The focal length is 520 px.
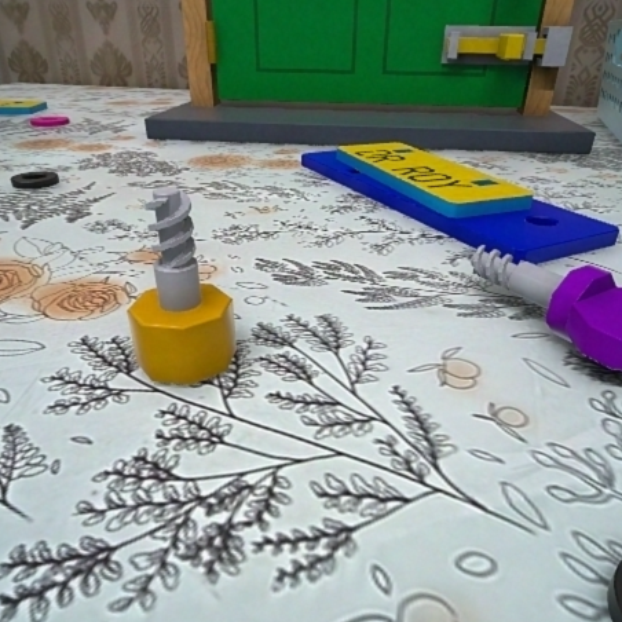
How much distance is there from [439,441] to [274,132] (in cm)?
32.4

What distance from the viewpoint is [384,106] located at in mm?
468

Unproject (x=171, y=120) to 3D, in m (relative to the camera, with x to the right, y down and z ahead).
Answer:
(-0.105, -0.143, 0.392)

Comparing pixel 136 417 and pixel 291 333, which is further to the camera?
pixel 291 333

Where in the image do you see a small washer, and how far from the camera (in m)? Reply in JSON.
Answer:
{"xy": [33, 179], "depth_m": 0.281}

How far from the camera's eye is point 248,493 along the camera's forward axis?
3.85 inches

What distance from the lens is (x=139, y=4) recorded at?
0.716 meters

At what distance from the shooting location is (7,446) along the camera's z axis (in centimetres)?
10.8

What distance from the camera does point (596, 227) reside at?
0.698ft

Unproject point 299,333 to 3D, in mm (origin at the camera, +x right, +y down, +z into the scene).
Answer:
(-3, 7, 150)

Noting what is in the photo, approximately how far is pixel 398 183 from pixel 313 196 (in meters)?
0.046

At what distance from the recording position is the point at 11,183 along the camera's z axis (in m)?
0.282

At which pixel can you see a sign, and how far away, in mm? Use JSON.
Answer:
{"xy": [533, 238], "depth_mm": 201}

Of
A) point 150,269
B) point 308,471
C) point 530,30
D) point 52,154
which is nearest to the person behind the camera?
point 308,471

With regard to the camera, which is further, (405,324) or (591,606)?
(405,324)

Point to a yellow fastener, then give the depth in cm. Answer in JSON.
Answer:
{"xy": [193, 311], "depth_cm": 12.5}

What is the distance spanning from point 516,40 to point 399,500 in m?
0.378

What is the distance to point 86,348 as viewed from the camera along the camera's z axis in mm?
142

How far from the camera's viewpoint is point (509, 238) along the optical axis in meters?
0.200

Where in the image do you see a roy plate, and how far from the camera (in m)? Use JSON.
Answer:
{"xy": [395, 168], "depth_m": 0.269}

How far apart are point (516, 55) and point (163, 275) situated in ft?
1.172
